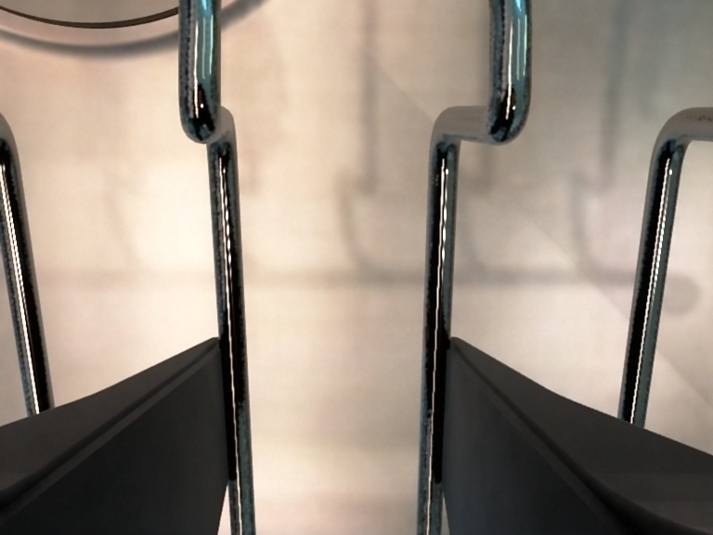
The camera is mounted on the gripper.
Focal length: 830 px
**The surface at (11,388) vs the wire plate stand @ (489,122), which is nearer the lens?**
the wire plate stand @ (489,122)

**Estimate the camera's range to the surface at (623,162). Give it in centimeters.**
around 18.7 centimeters

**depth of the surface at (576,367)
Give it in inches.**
around 8.0 inches

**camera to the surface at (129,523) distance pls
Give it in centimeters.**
around 6.7 centimeters

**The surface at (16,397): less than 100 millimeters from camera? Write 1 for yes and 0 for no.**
0

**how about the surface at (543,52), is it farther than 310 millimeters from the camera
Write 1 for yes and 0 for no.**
0

